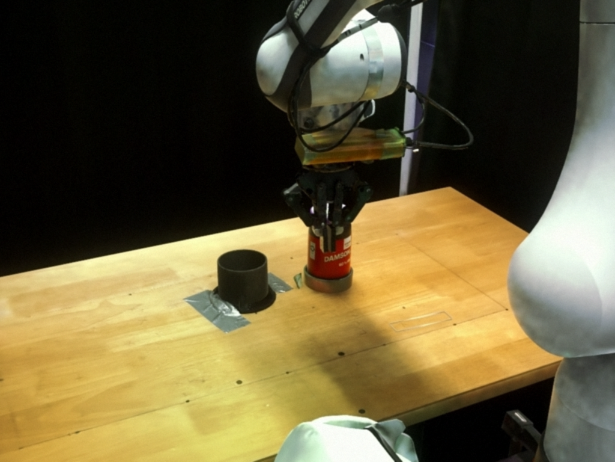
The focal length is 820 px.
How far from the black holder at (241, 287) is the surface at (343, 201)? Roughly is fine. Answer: About 0.7m.
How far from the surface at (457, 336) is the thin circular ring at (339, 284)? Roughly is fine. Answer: About 0.2m.
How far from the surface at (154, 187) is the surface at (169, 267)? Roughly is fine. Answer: About 0.3m.
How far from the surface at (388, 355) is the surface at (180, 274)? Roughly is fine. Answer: About 0.4m.
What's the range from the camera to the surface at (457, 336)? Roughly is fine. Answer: Approximately 1.2m.
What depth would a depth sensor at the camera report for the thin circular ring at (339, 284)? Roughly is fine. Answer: Maybe 1.3m.
